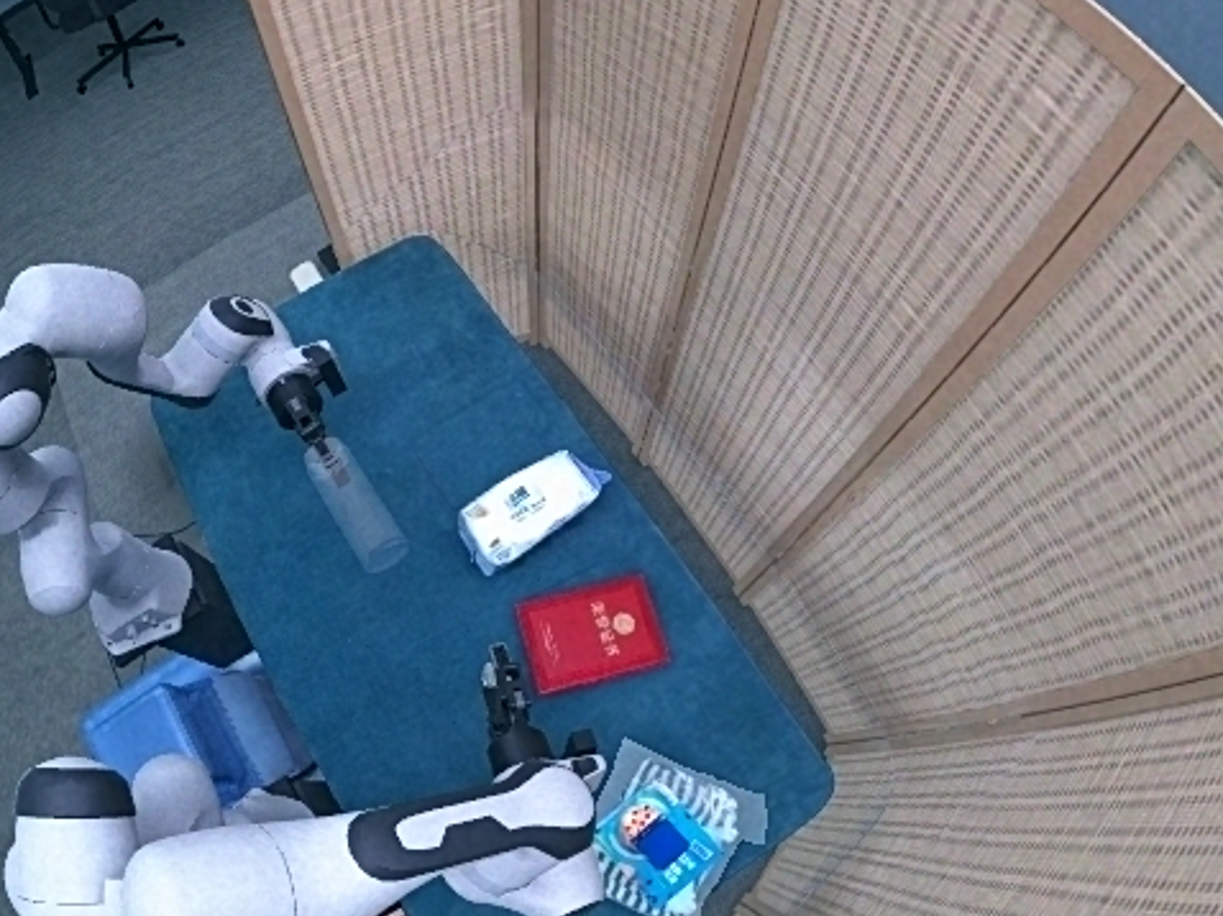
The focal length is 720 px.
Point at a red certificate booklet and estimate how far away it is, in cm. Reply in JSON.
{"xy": [620, 638], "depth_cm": 116.9}
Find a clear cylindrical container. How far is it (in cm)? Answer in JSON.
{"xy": [349, 500], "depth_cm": 91.0}
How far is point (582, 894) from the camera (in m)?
0.68
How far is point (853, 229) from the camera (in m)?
0.84
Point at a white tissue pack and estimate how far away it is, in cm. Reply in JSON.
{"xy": [500, 513], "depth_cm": 113.9}
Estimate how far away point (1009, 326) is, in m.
0.69
